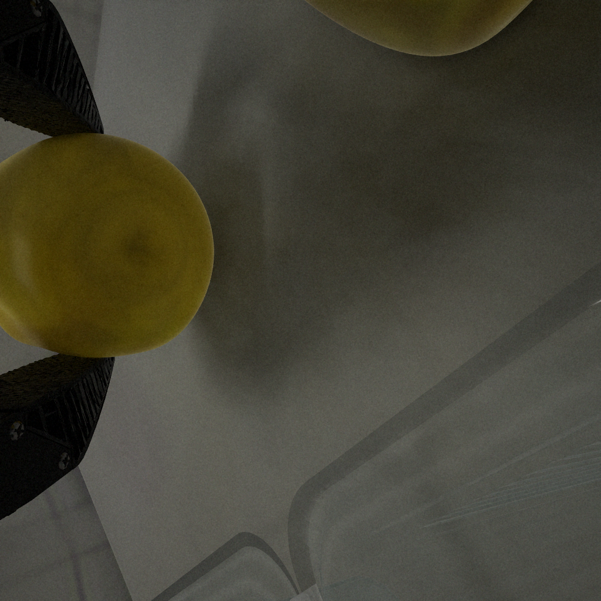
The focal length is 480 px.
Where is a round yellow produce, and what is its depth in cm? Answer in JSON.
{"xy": [106, 245], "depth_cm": 14.1}
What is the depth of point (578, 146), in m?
0.098
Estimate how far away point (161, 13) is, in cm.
22.5
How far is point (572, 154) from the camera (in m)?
0.099
